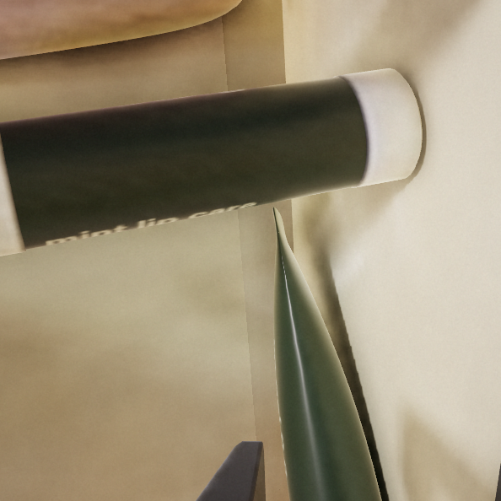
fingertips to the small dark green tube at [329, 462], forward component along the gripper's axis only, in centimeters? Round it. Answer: 3 centimeters
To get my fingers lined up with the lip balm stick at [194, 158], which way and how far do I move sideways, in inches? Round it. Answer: Left by 1 inch
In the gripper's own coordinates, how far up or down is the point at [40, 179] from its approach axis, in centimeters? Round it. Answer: Up by 4 centimeters
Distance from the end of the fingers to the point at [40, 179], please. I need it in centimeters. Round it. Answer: 5 centimeters
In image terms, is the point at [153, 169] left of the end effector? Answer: Yes
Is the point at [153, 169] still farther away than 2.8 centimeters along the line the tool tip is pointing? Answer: No
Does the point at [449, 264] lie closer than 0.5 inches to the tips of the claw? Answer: No
